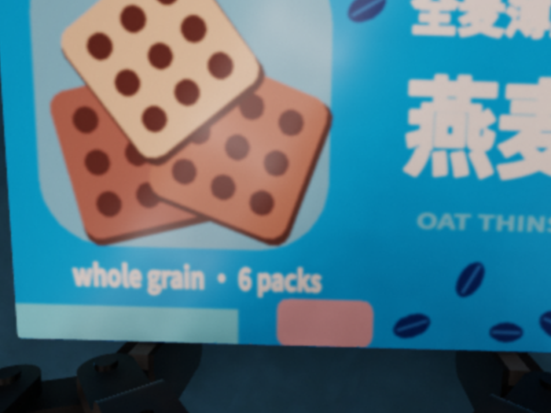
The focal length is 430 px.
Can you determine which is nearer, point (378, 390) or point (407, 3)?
point (407, 3)

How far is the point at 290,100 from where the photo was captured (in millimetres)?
102

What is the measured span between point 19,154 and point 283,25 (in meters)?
0.07

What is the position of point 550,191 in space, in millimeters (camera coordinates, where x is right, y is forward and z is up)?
(67, 97, 4)

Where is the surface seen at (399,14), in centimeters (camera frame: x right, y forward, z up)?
(2.9, 9.6, 4.5)

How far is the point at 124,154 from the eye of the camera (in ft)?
0.36

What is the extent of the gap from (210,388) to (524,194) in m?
0.14

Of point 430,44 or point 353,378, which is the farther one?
point 353,378

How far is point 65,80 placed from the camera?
10.8cm

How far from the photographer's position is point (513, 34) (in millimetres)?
93

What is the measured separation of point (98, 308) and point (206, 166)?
0.150 feet

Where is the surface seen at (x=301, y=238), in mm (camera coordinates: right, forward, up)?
(7, 106, -8)

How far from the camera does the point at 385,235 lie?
10.4 cm

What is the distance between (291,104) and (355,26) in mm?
24

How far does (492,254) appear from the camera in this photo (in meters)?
0.10

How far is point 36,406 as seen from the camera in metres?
0.10

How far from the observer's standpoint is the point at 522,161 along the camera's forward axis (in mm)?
97

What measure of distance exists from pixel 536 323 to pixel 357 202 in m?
0.06

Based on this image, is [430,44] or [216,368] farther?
[216,368]

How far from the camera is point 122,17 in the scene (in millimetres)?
104

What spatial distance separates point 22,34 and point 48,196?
0.04 m
